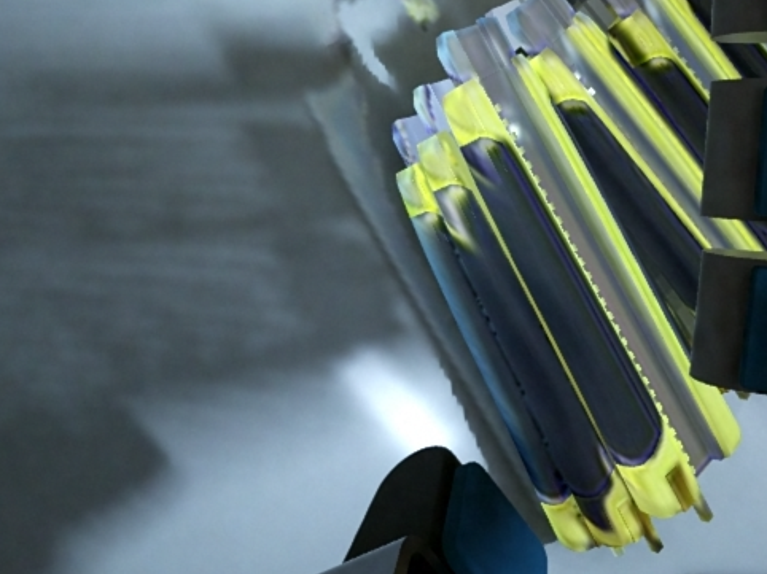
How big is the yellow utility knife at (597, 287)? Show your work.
True span ~ 14.2 cm
Endpoints: (466, 27), (713, 516)
Span in the image = sqrt((713 - 466)**2 + (516 - 27)**2) = 548 px
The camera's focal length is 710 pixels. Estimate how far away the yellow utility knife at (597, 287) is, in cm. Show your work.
Depth = focal length * true span / span in the image = 710 * 14.2 / 548 = 18.4 cm
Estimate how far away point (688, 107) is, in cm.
20.8
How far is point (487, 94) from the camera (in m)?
0.177
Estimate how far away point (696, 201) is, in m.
0.208
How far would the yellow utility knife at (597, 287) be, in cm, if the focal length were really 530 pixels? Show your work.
Depth = focal length * true span / span in the image = 530 * 14.2 / 548 = 13.7 cm
